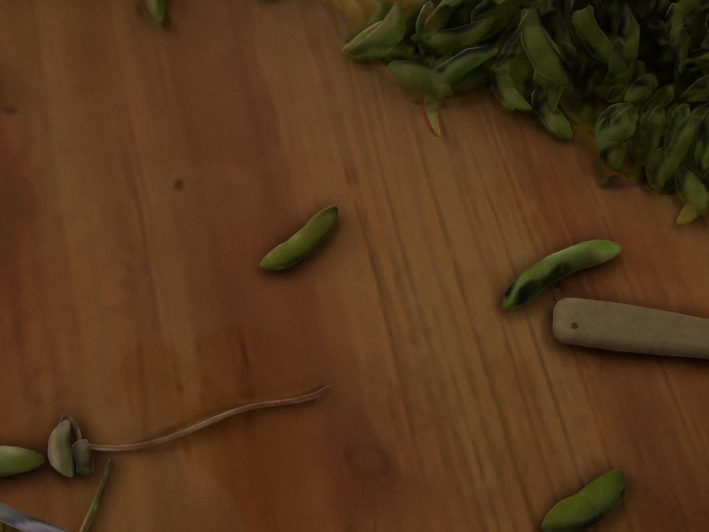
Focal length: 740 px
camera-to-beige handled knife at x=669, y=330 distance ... 34.3cm.
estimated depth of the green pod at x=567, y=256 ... 35.7cm.
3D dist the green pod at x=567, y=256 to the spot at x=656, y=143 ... 7.9cm.
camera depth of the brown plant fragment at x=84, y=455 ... 32.4cm.
